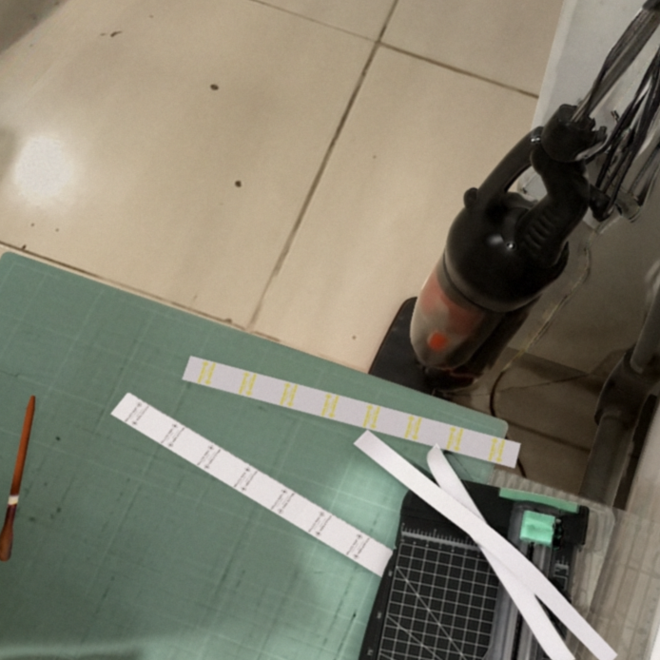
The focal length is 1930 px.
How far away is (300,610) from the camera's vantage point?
1.482 meters

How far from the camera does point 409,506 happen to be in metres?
1.518

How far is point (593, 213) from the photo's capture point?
209.1 centimetres

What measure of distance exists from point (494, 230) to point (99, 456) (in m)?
0.749

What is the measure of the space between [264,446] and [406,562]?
0.153 m

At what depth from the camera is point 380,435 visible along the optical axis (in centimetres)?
156.7

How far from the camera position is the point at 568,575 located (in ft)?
4.919

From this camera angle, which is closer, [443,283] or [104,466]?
[104,466]

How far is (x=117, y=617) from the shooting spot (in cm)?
146.8

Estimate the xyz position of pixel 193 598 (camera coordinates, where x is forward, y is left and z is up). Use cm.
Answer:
(148.0, 10.5, -20.6)

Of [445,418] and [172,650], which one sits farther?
[445,418]

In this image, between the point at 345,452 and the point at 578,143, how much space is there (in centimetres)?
59.0

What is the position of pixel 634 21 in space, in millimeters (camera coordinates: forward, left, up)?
(1854, -292, 296)

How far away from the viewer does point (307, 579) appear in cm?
149.6

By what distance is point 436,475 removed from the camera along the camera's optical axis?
1.532m

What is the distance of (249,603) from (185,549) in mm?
67
